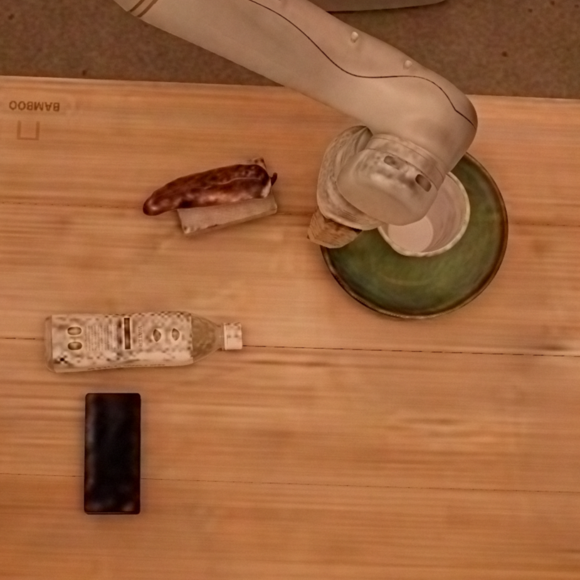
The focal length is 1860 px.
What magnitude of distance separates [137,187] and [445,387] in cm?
40.9

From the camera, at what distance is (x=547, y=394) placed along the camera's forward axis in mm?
2057

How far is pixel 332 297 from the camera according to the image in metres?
2.07

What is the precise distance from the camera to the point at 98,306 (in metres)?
2.06

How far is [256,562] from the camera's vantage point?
6.606ft

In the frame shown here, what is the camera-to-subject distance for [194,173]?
80.35 inches

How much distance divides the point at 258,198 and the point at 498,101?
11.92 inches

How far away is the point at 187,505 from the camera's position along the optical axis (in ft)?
6.63

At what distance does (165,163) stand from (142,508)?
0.39 metres

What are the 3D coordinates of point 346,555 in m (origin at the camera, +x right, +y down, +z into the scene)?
(0.061, 0.289, 2.018)

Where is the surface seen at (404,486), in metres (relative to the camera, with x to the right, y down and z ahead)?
(0.126, 0.215, 2.034)

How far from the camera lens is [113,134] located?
82.25 inches

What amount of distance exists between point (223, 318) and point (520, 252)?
34.1 centimetres

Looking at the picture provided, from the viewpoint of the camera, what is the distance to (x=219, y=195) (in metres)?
2.03

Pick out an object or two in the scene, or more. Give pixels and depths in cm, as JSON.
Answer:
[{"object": "reddish-brown curved cylinder", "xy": [221, 193], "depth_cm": 202.5}, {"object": "dark rectangular block", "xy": [115, 434], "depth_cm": 200.1}]
